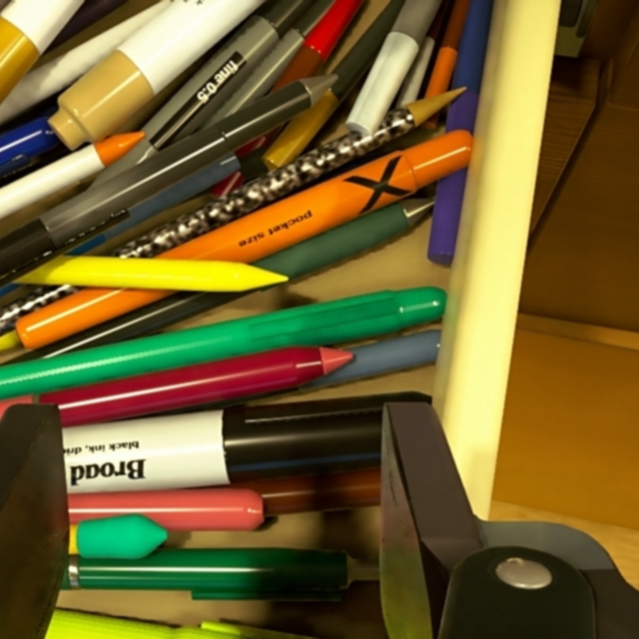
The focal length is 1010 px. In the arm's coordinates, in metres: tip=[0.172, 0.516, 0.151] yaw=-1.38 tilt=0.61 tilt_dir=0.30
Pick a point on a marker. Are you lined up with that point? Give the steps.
Marker: at (17, 37)
Going straight down, the gripper lands at: (289, 537)
Offset right in the picture ≈ -0.073 m
Offset up in the picture ≈ 0.133 m
Picture right, in the arm's axes = (cos(yaw), sin(yaw)) = (cos(-1.38), sin(-1.38)) = (0.190, -0.982)
Picture up, in the arm's axes = (-sin(yaw), cos(yaw)) = (0.982, 0.190)
Move = offset right × picture right + offset up × picture up = -0.073 × (0.190, -0.982) + 0.133 × (0.982, 0.190) = (0.117, 0.097) m
New position = tip + move = (0.172, 0.516) + (0.117, 0.097) = (0.289, 0.613) m
Distance to move = √(0.117² + 0.097²) = 0.152 m
Lined up (within 0.02 m)? 0.152 ≥ 0.02, so no
